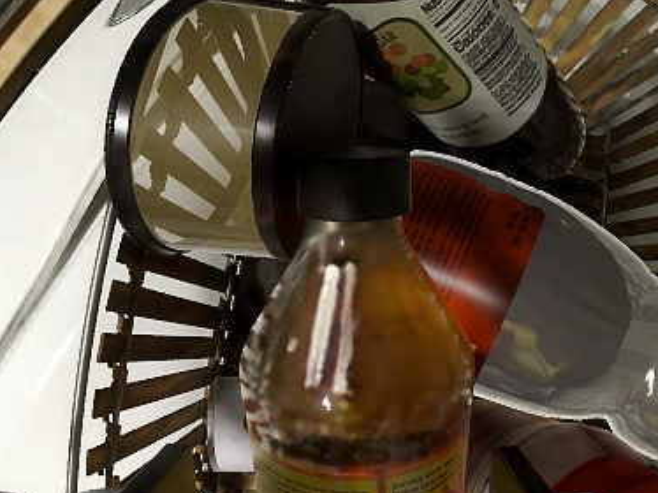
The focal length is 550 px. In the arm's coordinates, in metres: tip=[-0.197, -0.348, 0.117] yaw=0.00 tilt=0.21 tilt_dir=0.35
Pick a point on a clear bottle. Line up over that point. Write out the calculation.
Clear bottle: pixel (565, 330)
Where the gripper would land: (318, 415)
Error right in the image ≈ 0.076 m
Error up in the image ≈ 0.036 m
Image right, in the arm's axes = (cos(yaw), sin(yaw)) = (cos(0.00), sin(0.00)) = (1.000, 0.000)
Image up, in the arm's axes = (-sin(yaw), cos(yaw)) = (0.000, 1.000)
Move = error right × image right + error up × image up = 0.076 × (1.000, 0.000) + 0.036 × (0.000, 1.000) = (0.076, 0.036) m
Target = tip + move = (-0.197, -0.348) + (0.076, 0.036) = (-0.121, -0.312) m
Distance to move = √(0.076² + 0.036²) = 0.084 m
Already lined up (within 0.02 m)? 0.084 ≥ 0.02, so no
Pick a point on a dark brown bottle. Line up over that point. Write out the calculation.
Dark brown bottle: pixel (456, 83)
Where the gripper would land: (318, 415)
Error right in the image ≈ 0.046 m
Error up in the image ≈ 0.122 m
Image right, in the arm's axes = (cos(yaw), sin(yaw)) = (cos(0.00), sin(0.00)) = (1.000, 0.000)
Image up, in the arm's axes = (-sin(yaw), cos(yaw)) = (0.000, 1.000)
Move = error right × image right + error up × image up = 0.046 × (1.000, 0.000) + 0.122 × (0.000, 1.000) = (0.046, 0.122) m
Target = tip + move = (-0.197, -0.348) + (0.046, 0.122) = (-0.151, -0.226) m
Distance to move = √(0.046² + 0.122²) = 0.130 m
Already lined up (within 0.02 m)? 0.130 ≥ 0.02, so no
